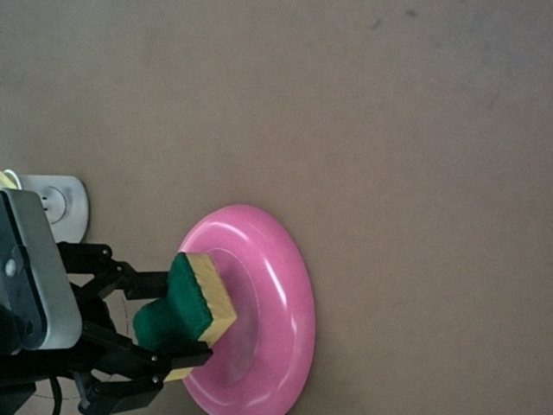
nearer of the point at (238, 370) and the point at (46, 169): point at (238, 370)
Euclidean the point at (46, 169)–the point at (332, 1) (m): 0.541
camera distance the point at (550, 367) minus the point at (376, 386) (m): -0.105
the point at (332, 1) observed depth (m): 0.612
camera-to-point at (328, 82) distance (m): 0.613
